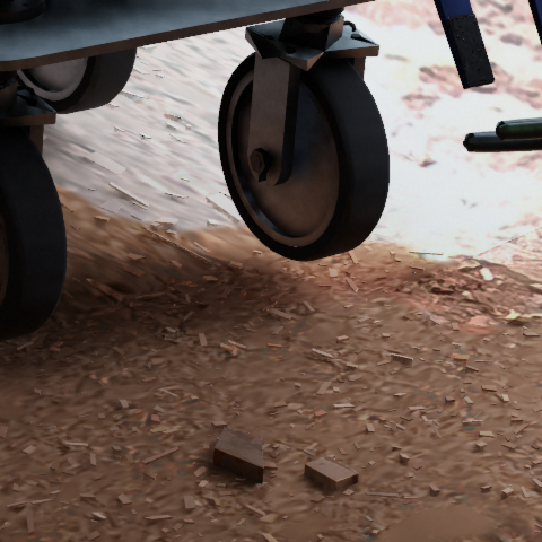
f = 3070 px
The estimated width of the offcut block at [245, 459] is 0.04 metres.
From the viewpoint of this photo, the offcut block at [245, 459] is 2.23 metres away.
